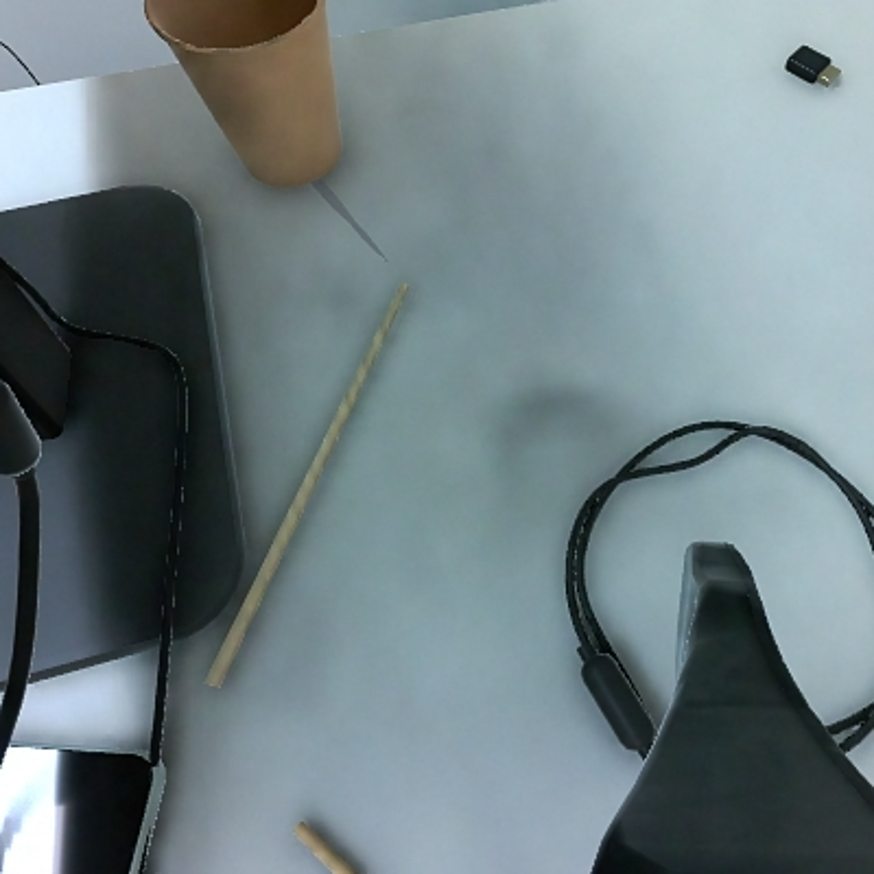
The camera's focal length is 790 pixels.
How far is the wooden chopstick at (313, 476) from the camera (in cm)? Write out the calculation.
Actual span ≈ 18.8 cm
Endpoints: (211, 685), (408, 284)
Span in the image = √((408 − 211)² + (685 − 284)²) = 447 px
Distance from the camera = focal length × actual span ÷ span in the image = 790 × 18.8 ÷ 447 = 33.2 cm
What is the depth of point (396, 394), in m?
0.345
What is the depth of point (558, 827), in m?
0.269
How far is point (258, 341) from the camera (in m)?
0.357
